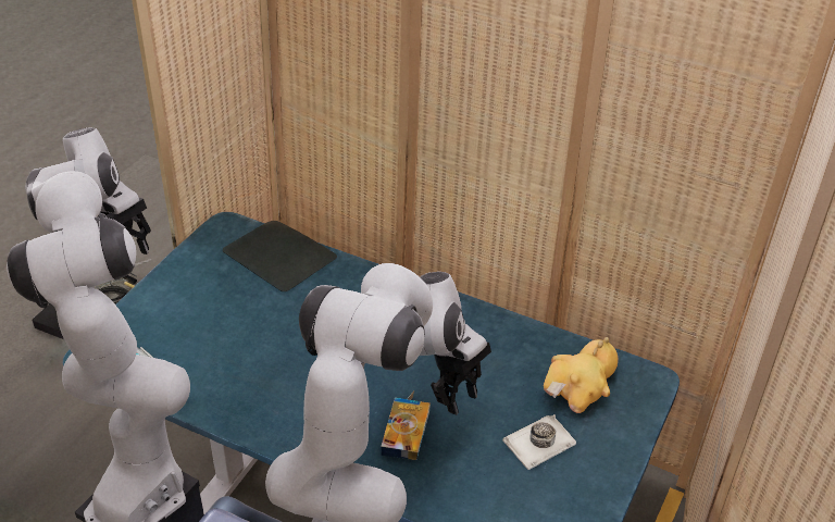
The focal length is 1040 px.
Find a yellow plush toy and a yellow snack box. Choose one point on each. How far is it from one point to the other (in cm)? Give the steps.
Yellow plush toy: pixel (571, 383), depth ≈ 243.1 cm
Yellow snack box: pixel (394, 446), depth ≈ 234.9 cm
Gap across the image ≈ 43.3 cm
Depth gap = 243.1 - 234.9 = 8.2 cm
Total distance = sqrt(gap across the image^2 + depth gap^2) = sqrt(43.3^2 + 8.2^2) = 44.1 cm
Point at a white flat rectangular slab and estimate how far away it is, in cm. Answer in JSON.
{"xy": [527, 457], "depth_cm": 236.2}
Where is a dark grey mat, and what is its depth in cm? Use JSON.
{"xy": [257, 249], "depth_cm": 289.3}
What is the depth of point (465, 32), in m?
2.615
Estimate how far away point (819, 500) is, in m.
2.115
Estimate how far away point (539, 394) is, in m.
2.515
